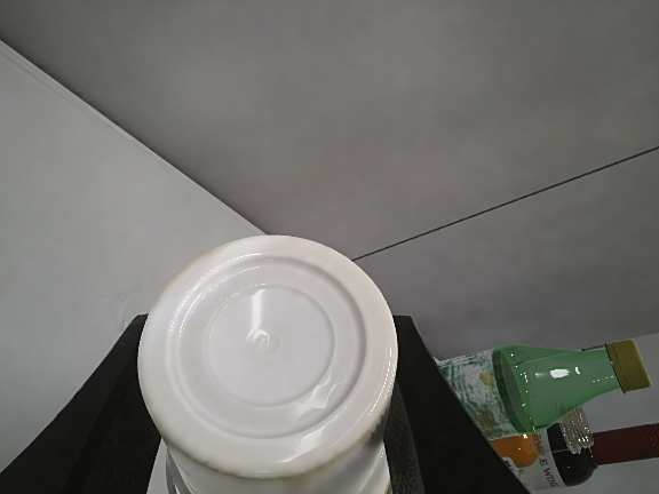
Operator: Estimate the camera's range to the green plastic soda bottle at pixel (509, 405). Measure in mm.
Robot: ~356 millimetres
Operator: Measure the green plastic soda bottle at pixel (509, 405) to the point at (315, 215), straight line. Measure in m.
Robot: ~0.217 metres
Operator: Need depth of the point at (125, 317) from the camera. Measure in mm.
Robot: ~308 millimetres
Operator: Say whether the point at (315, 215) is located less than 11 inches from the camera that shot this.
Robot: no
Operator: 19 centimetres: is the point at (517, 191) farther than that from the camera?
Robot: yes
